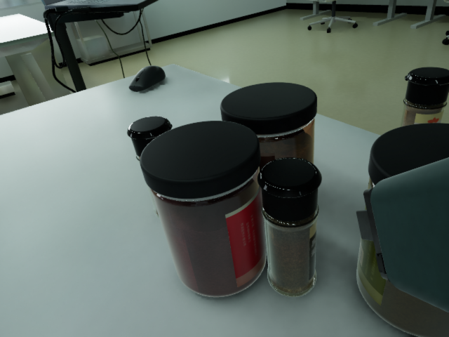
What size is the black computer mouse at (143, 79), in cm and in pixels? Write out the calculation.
True size: about 9.2 cm
Edges: (129, 87), (162, 69)
Apparent size = sqrt((162 - 129)^2 + (87 - 69)^2) = 38 px
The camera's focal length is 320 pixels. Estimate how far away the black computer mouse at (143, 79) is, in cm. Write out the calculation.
Distance = focal length * true size / apparent size = 320 * 9.2 / 38 = 77.5 cm
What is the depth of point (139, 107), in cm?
65.9
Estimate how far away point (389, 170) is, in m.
0.178
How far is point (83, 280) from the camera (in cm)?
29.9
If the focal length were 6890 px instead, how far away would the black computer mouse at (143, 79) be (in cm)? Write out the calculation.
Distance = focal length * true size / apparent size = 6890 * 9.2 / 38 = 1668.1 cm
